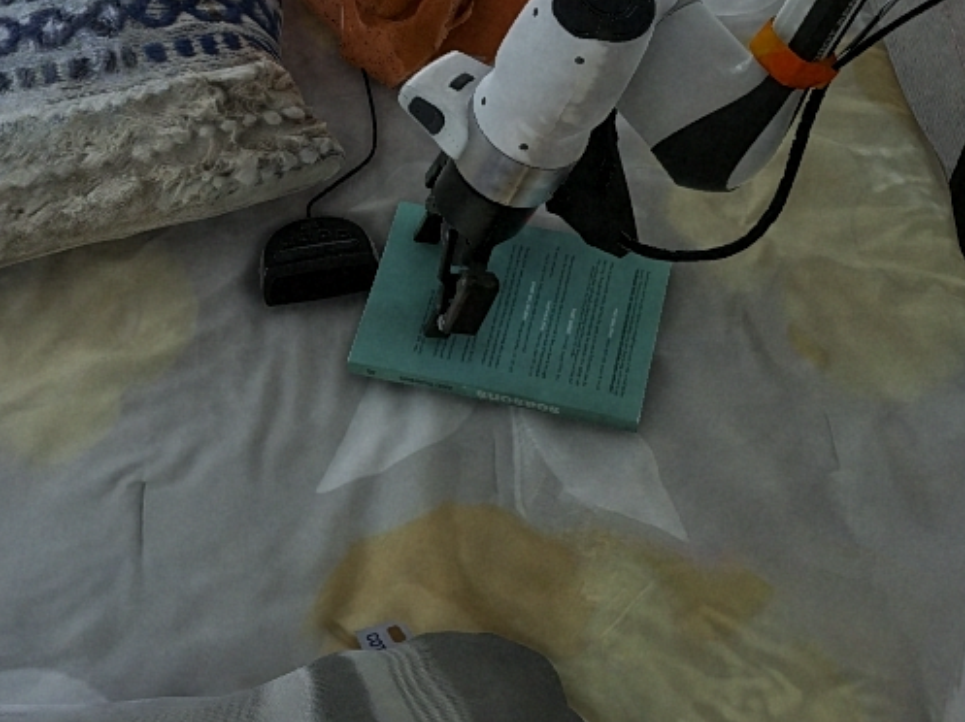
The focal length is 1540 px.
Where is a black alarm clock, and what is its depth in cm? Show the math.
Position in the image: (321, 245)
Opposite edges: (260, 267), (376, 248)
Size in the image = √((376 − 260)² + (267 − 248)²) = 118 px
Physical size ≈ 9.6 cm
Distance = focal length × physical size ÷ size in the image = 1540 × 9.6 ÷ 118 = 125.3 cm
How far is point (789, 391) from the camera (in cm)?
123.3
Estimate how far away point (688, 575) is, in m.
1.152
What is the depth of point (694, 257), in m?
1.107
